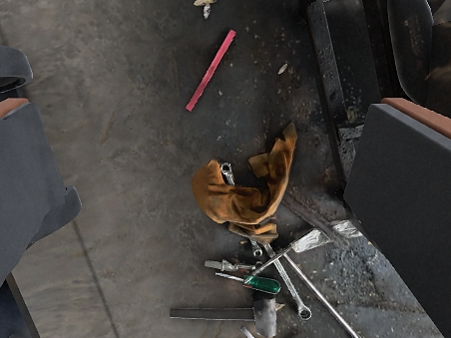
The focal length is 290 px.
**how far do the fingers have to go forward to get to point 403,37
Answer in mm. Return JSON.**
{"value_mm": 217}

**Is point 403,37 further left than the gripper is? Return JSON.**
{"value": false}

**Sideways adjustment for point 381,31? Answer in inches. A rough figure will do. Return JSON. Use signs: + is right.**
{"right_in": 7}

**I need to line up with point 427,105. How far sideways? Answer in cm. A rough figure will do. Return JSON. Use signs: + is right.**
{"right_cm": 21}

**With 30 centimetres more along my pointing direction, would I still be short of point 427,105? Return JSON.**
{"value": false}

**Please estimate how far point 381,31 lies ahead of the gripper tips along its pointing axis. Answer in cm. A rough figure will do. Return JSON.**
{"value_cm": 24}

